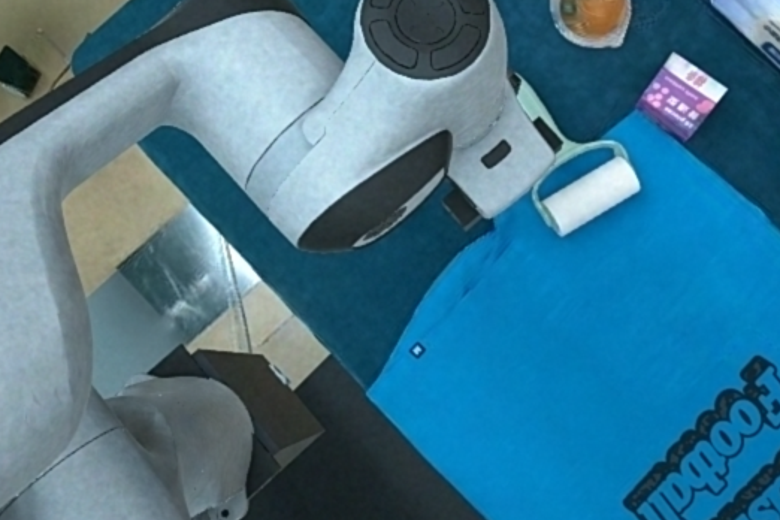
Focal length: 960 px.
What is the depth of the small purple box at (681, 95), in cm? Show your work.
Physical size ≈ 7.6 cm
Edge pixels: (659, 126), (700, 70)
Size in the image = sqrt((700 - 659)^2 + (126 - 70)^2) = 69 px
Distance = focal length * physical size / size in the image = 960 * 7.6 / 69 = 105.7 cm
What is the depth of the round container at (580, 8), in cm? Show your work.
Physical size ≈ 9.2 cm
Edge pixels: (550, 8), (630, 8)
Size in the image = 630 - 550 = 80 px
Distance = focal length * physical size / size in the image = 960 * 9.2 / 80 = 110.4 cm
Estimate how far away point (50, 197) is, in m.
0.44
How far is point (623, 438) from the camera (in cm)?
99.2
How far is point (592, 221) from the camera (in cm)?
104.5
